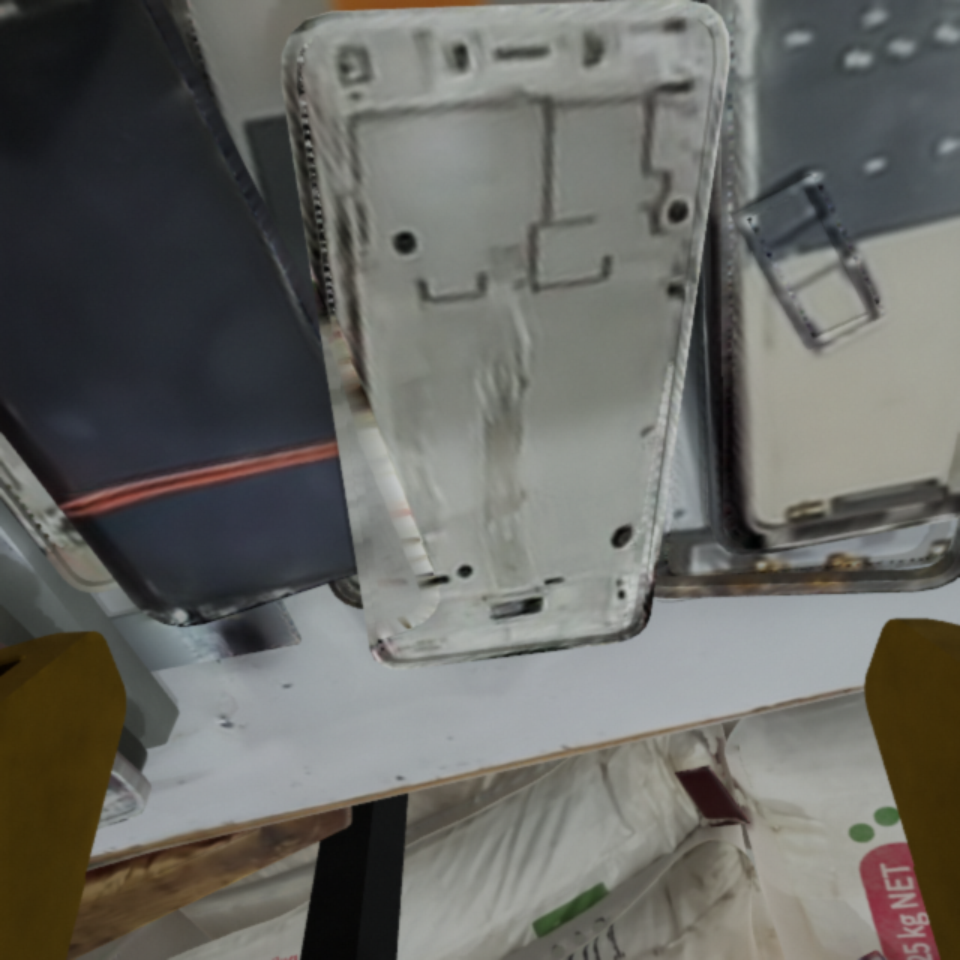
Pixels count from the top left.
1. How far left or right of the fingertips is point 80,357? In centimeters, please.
It comes to 8.1 cm to the left.
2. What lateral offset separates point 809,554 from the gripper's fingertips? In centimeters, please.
Maybe 8.3 cm to the right.
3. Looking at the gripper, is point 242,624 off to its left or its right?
Pretty sure it's left.
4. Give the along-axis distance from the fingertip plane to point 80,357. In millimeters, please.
Looks like 69 mm.
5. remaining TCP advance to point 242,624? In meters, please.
Something like 0.089 m.
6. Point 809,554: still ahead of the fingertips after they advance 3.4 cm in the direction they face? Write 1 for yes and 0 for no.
1
